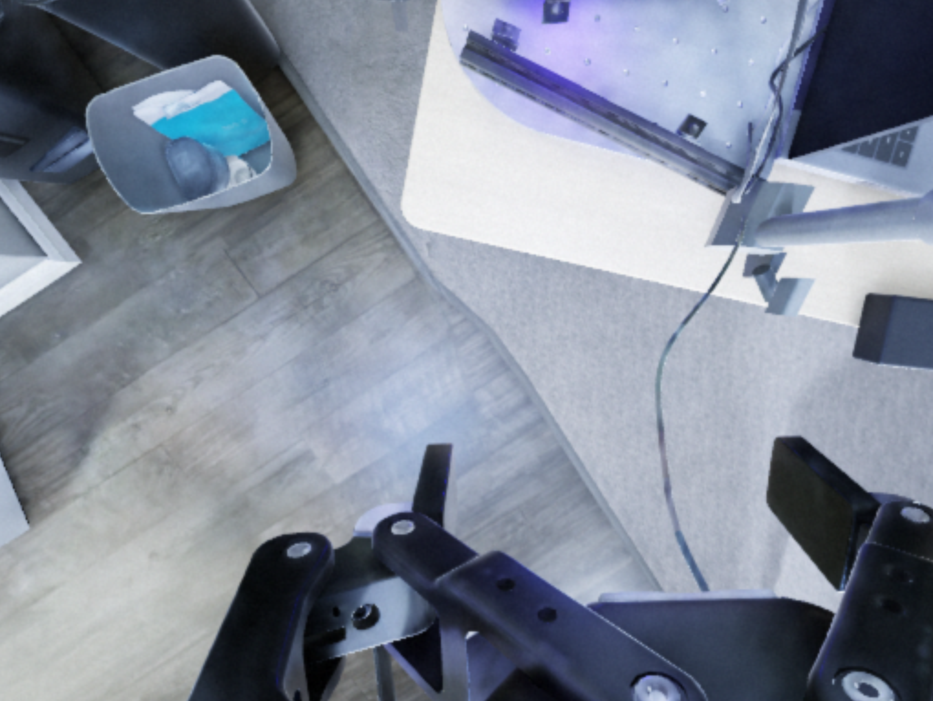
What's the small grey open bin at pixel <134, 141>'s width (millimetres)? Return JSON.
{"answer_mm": 294}
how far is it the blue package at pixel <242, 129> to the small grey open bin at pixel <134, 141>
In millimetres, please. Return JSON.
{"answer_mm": 192}
